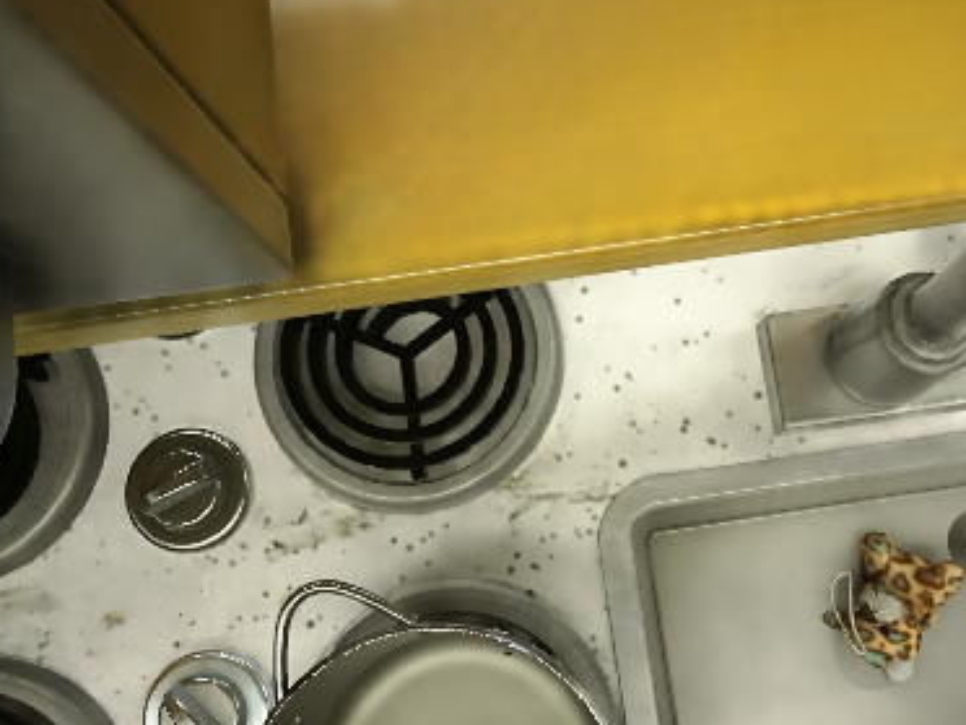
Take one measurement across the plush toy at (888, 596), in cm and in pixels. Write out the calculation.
Real size ≈ 5.7 cm
Endpoints: (857, 652), (913, 553)
Size in pixels = √((913 - 857)² + (652 - 553)²) = 114 px
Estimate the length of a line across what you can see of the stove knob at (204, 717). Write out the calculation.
Real size ≈ 3.5 cm
Endpoints: (158, 717), (246, 717)
Size in pixels = 246 - 158 = 88 px
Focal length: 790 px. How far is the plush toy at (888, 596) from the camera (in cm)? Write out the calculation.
Depth = focal length × real size / size in pixels = 790 × 5.7 / 114 = 39.5 cm
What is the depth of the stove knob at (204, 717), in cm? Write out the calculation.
Depth = focal length × real size / size in pixels = 790 × 3.5 / 88 = 31.4 cm
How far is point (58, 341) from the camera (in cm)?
10.8
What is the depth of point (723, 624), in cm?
40.5
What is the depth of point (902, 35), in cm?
10.9
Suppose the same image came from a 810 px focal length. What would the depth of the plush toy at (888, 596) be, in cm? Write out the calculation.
Depth = focal length × real size / size in pixels = 810 × 5.7 / 114 = 40.5 cm
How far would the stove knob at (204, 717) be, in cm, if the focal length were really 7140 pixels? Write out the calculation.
Depth = focal length × real size / size in pixels = 7140 × 3.5 / 88 = 284.0 cm
